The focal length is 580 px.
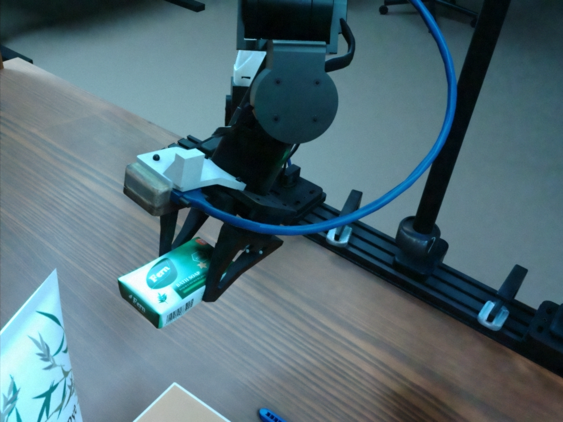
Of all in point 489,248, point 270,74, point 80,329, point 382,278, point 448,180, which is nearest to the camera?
point 270,74

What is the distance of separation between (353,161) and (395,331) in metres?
1.707

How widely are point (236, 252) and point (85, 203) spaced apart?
14.89 inches

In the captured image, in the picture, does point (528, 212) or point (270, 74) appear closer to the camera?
point (270, 74)

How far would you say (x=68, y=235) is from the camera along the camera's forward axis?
28.12 inches

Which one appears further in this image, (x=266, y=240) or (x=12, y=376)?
(x=266, y=240)

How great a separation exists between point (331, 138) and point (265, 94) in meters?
2.078

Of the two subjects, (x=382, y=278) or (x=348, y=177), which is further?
(x=348, y=177)

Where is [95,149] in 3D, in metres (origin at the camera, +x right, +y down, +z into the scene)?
(-0.279, -0.093, 0.871)

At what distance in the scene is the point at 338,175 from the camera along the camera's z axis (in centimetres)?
222.3

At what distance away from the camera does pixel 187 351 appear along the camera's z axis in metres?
0.595

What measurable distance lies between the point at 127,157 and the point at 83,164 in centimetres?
6.3

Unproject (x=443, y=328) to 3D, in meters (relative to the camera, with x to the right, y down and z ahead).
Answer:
(0.182, 0.132, 0.655)

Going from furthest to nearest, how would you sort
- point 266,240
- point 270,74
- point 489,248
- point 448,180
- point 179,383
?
point 489,248
point 448,180
point 179,383
point 266,240
point 270,74

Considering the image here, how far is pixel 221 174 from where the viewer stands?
451 mm

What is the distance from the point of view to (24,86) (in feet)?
3.285

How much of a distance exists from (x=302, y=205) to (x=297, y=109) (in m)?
0.368

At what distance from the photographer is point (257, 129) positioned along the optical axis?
0.456 metres

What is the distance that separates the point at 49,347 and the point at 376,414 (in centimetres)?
40.0

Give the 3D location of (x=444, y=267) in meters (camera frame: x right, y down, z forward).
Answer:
(0.200, 0.070, 0.713)

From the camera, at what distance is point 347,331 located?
637 mm

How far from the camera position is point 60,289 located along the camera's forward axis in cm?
64.4

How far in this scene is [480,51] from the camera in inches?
22.71
